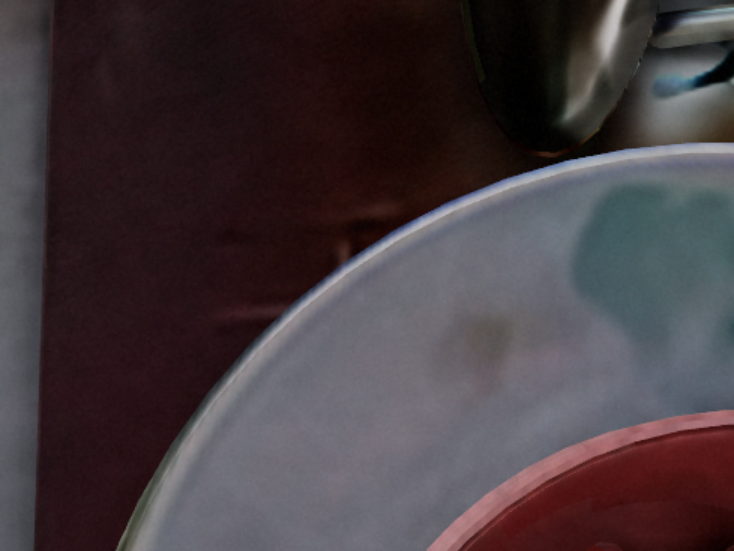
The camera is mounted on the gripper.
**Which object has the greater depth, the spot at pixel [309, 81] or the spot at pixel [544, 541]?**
spot at pixel [309, 81]

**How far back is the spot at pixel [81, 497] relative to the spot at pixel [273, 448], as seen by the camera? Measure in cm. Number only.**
8.1

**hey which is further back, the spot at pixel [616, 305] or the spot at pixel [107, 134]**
spot at pixel [107, 134]

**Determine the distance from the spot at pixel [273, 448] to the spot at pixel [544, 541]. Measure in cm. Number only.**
4.5

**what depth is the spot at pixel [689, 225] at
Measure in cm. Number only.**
15.9

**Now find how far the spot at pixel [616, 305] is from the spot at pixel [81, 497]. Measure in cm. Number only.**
14.2

